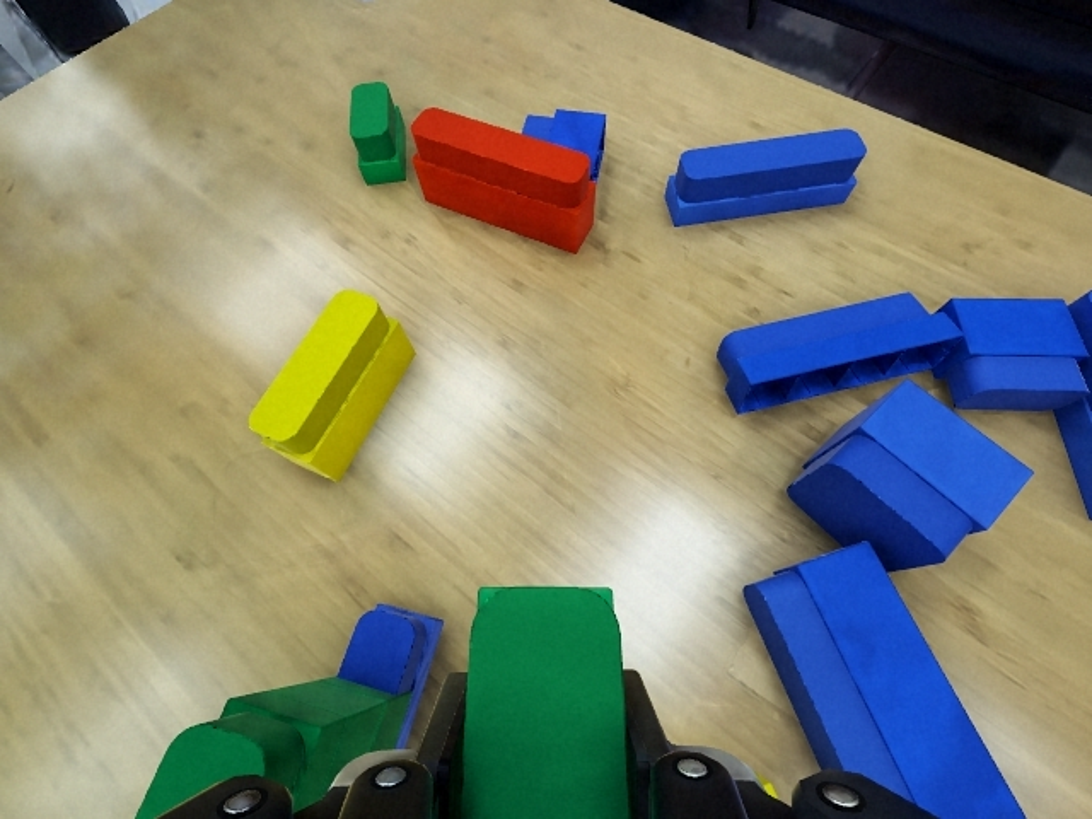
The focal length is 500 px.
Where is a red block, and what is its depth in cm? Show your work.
Pixel: (482, 171)
Edges: (416, 149), (593, 208)
Size in the image = √((593 - 416)² + (208 - 149)²) = 187 px
Physical size ≈ 12.6 cm
Depth = focal length × physical size / size in the image = 500 × 12.6 / 187 = 33.7 cm
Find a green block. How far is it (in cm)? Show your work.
Pixel: (521, 645)
Edges: (466, 702), (624, 702)
Size in the image = 624 - 466 = 158 px
Physical size ≈ 2.8 cm
Depth = focal length × physical size / size in the image = 500 × 2.8 / 158 = 8.9 cm
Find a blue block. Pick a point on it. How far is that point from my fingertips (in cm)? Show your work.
Where the fingertips would meet: at (544, 719), depth ≈ 11.5 cm
Blue block: at (1038, 338), depth ≈ 28.0 cm
Forward = object depth - fingertip depth = 28.0 - 11.5 = 16.5 cm
Right of the fingertips ≈ 27.6 cm
Down from the fingertips ≈ -11.1 cm
Distance = √(forward² + right² + down²) = √(16.5² + 27.6² + (-11.1)²) = 34.0 cm
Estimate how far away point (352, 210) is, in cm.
38.1
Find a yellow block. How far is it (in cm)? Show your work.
Pixel: (311, 427)
Edges: (288, 458), (380, 305)
Size in the image = √((380 - 288)² + (458 - 305)²) = 179 px
Physical size ≈ 9.4 cm
Depth = focal length × physical size / size in the image = 500 × 9.4 / 179 = 26.3 cm
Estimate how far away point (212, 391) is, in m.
0.323
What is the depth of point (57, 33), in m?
0.547
